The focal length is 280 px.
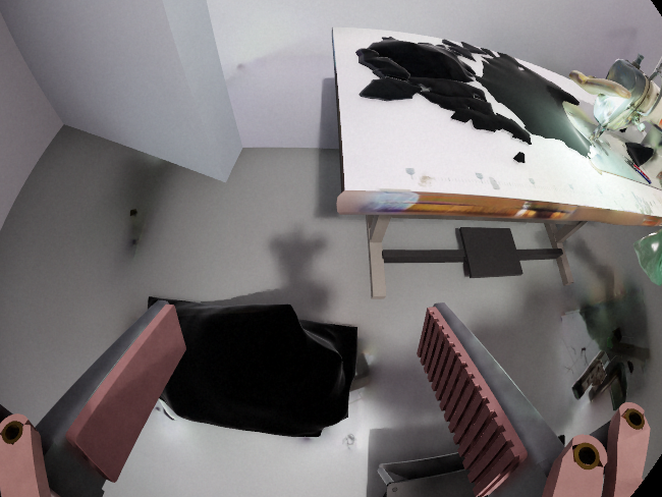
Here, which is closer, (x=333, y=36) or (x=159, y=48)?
(x=333, y=36)

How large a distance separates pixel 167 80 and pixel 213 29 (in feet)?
0.883

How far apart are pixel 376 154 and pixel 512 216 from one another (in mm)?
212

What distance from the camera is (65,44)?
0.685m

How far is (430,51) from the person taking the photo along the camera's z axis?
1.423 feet

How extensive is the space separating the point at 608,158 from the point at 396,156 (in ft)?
1.821

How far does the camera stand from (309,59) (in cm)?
92.2

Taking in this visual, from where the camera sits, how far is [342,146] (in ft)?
1.119

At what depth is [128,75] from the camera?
2.629 ft

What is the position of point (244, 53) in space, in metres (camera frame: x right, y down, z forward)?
(-0.330, -0.763, 0.883)

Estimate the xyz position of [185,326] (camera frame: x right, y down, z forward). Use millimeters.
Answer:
(-449, 249, 778)

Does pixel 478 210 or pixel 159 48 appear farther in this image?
pixel 159 48

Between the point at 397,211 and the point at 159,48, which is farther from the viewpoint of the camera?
the point at 159,48

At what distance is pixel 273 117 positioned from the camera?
3.904ft

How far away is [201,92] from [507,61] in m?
1.007

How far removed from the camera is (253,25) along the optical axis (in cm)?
77.7

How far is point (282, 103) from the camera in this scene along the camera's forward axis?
1.117 metres
